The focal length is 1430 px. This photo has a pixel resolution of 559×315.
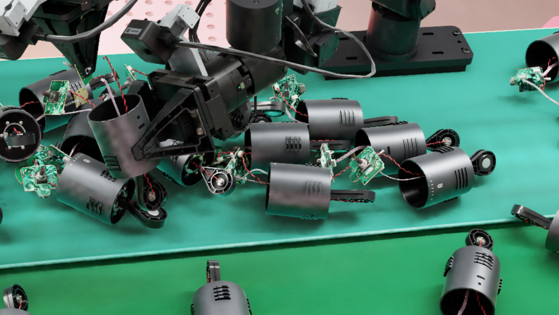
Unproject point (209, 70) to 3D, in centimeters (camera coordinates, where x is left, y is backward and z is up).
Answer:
(7.0, -143.3, 8.6)

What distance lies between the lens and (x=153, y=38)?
1.387m

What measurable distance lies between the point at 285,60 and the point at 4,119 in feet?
0.998

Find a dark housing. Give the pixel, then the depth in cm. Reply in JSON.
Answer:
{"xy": [112, 144], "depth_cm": 136.9}

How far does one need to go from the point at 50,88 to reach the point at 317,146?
298 mm

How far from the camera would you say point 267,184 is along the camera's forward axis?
5.019 ft

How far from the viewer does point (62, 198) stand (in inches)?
58.95

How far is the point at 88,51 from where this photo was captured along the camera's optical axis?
1365 millimetres

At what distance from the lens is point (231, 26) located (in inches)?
56.07

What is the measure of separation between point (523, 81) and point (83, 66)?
1.982 feet

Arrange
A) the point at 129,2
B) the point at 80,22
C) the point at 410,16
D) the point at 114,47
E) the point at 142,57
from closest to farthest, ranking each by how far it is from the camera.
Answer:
the point at 129,2 → the point at 80,22 → the point at 142,57 → the point at 410,16 → the point at 114,47

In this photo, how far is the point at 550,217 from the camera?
1.583 meters

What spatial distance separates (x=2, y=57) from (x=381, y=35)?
579mm

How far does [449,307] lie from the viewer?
1.462m

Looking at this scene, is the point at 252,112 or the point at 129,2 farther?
the point at 252,112

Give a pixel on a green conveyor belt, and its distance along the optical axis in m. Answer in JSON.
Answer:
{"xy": [498, 226], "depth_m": 1.577}

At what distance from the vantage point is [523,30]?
6.088ft

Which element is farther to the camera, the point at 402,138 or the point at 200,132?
the point at 402,138

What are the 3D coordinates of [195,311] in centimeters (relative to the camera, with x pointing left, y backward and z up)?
(8.1, -138.4, -14.8)
